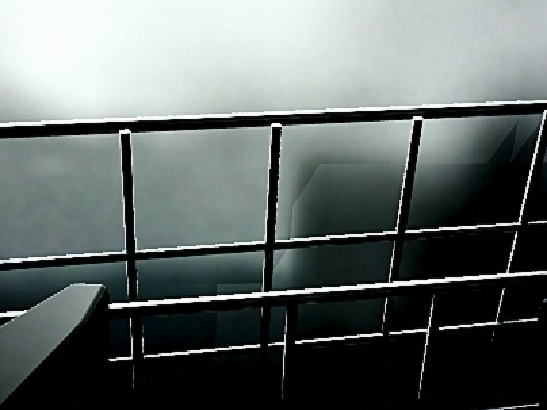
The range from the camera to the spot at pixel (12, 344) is nine centimetres.
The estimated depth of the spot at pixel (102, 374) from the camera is eleven centimetres.
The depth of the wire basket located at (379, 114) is eighteen centimetres.
